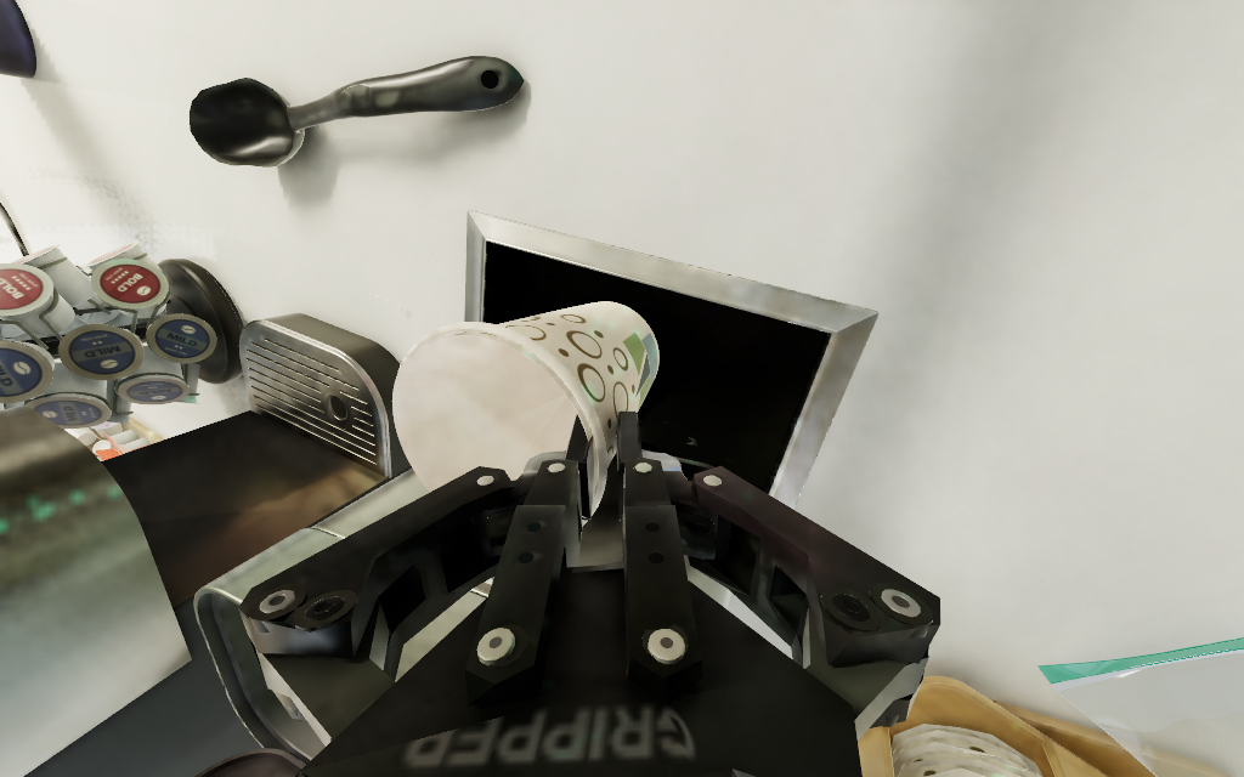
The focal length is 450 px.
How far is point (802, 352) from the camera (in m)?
0.41
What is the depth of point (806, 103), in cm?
23.5
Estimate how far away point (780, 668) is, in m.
0.07
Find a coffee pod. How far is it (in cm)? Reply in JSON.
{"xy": [188, 345], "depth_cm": 45.4}
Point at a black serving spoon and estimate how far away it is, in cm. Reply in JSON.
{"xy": [238, 122], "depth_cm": 37.7}
